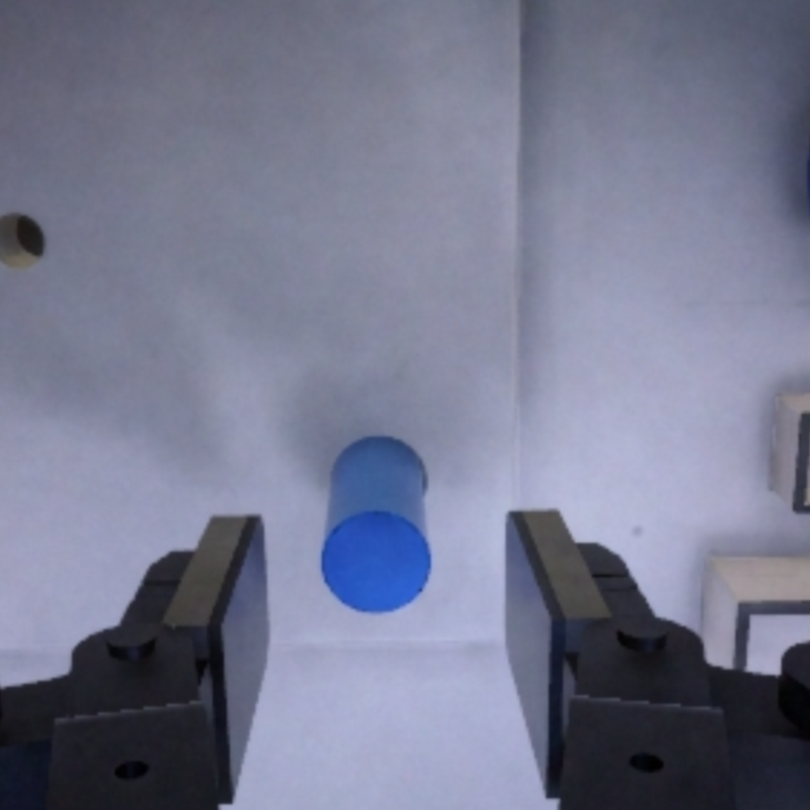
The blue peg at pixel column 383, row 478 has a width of 1.5 cm.
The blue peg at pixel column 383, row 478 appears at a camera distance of 17.6 cm.
